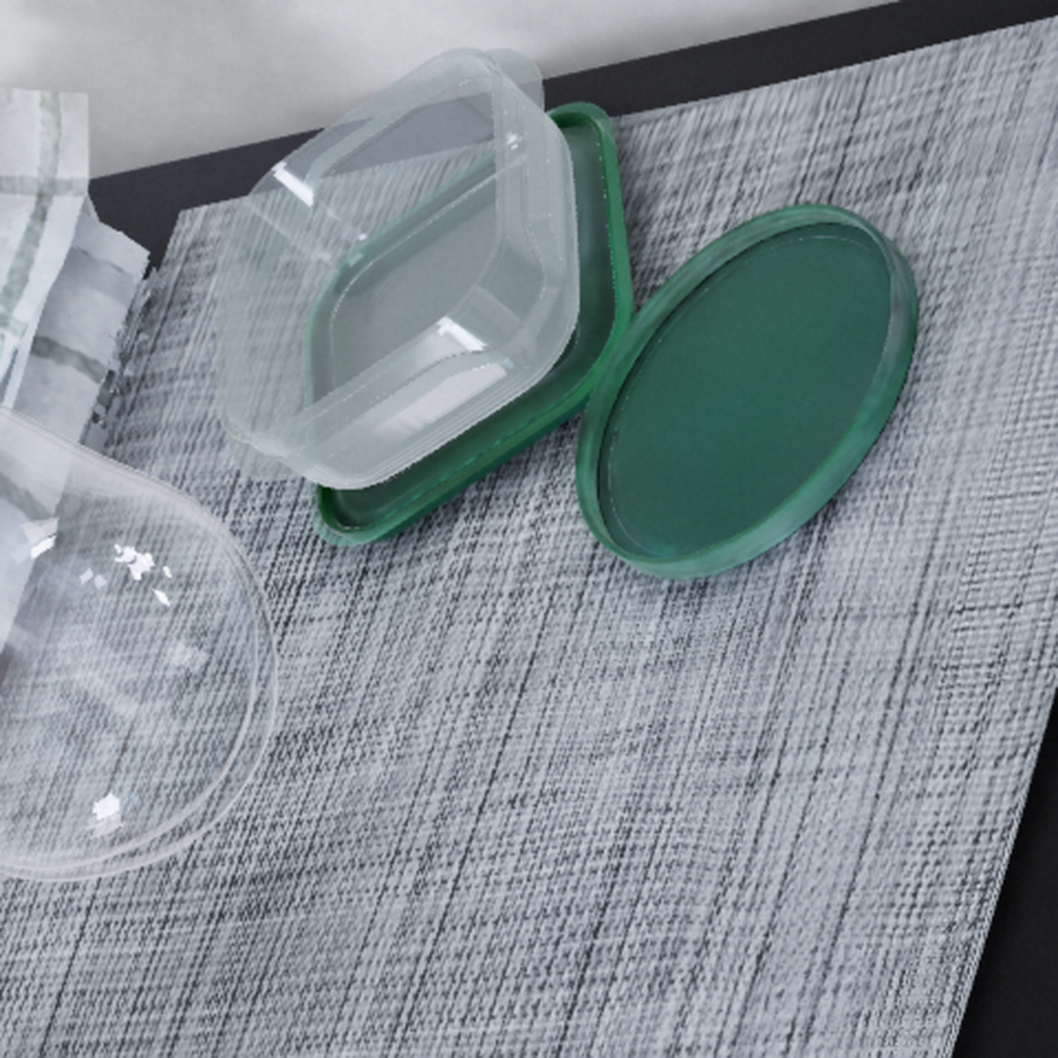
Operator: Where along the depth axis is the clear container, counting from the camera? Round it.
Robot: 4 feet
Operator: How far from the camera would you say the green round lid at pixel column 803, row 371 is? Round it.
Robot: 4 feet
